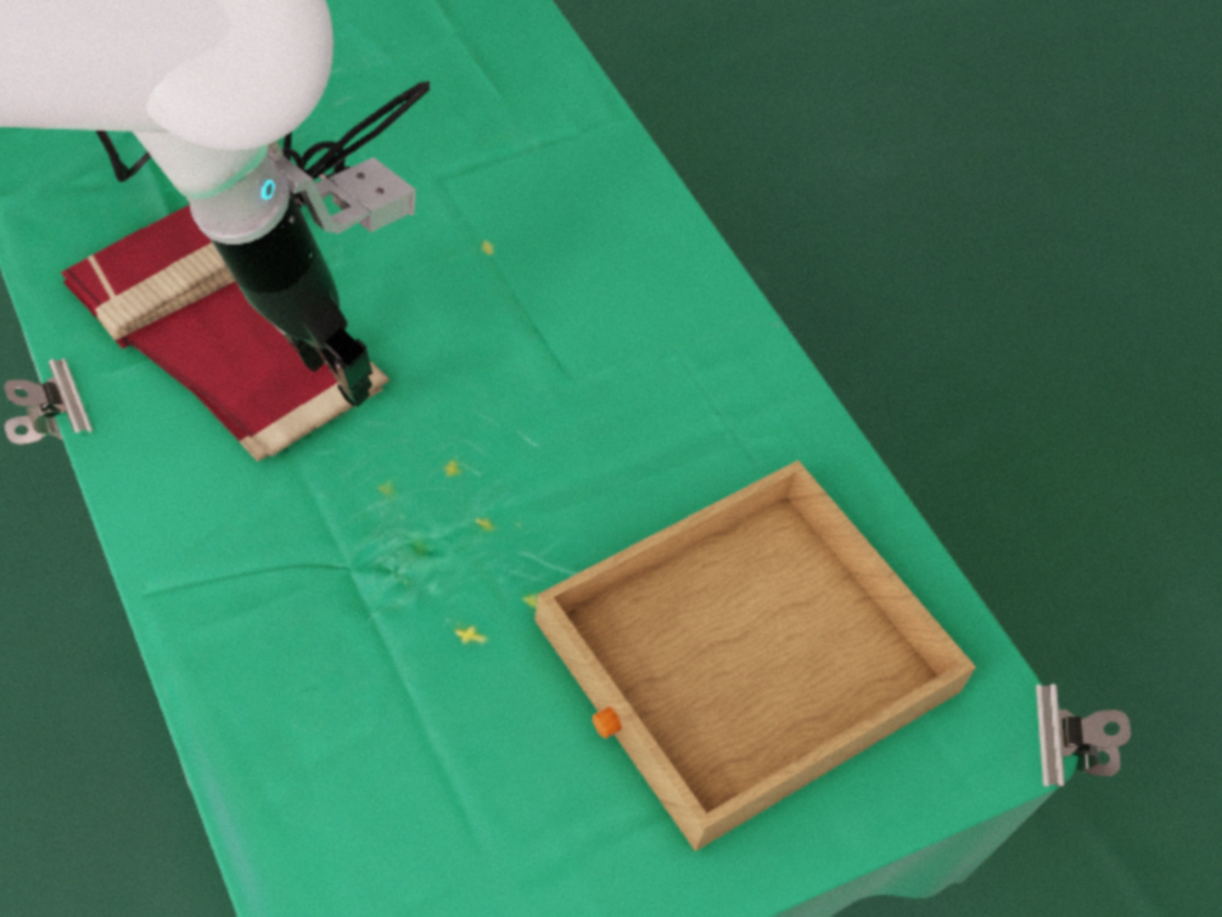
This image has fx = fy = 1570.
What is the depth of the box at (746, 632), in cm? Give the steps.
Real size ≈ 20.8 cm
Endpoints: (680, 521), (829, 770)
Apparent size = sqrt((829 - 680)^2 + (770 - 521)^2) = 290 px
Depth = focal length * real size / apparent size = 1570 * 20.8 / 290 = 112.6 cm
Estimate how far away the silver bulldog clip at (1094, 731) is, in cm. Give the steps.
Real size ≈ 5.9 cm
Endpoints: (1040, 736), (1130, 729)
Apparent size = sqrt((1130 - 1040)^2 + (736 - 729)^2) = 90 px
Depth = focal length * real size / apparent size = 1570 * 5.9 / 90 = 102.9 cm
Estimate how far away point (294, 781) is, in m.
1.073
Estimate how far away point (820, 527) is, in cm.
119.3
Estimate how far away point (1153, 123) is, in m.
2.508
